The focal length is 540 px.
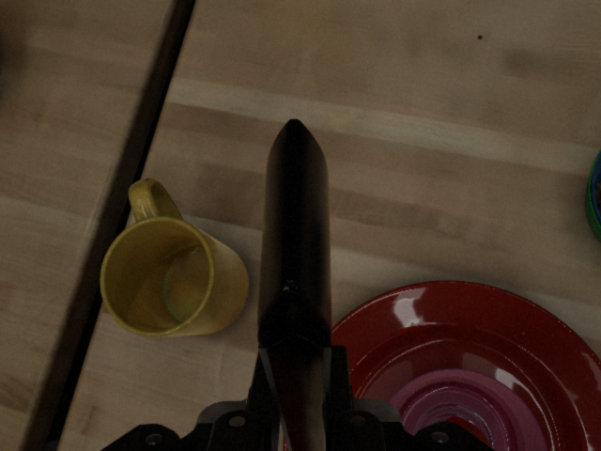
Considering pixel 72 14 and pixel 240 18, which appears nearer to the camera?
pixel 240 18

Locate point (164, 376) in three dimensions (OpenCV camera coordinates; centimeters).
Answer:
(-11.9, 13.2, 47.7)

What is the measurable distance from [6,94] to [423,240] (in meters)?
0.446

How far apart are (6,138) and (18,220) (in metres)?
0.088

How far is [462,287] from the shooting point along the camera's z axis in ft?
1.380

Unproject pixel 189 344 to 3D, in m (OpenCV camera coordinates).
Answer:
(-0.098, 0.105, 0.479)

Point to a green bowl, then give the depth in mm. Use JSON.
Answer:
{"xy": [595, 229], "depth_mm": 409}

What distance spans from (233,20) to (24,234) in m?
0.290

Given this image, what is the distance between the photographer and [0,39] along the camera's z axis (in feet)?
1.904

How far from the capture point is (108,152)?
1.741ft

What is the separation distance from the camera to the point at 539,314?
0.407 metres

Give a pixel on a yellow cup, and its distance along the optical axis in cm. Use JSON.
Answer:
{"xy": [139, 275], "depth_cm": 44.5}

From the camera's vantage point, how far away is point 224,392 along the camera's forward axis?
1.524 ft

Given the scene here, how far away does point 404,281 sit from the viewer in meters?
0.455

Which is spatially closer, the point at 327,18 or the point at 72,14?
the point at 327,18

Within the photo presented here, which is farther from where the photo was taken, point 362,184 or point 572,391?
point 362,184

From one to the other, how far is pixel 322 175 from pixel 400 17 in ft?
1.427

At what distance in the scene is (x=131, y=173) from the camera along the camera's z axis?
555 mm

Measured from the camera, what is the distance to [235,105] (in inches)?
20.38
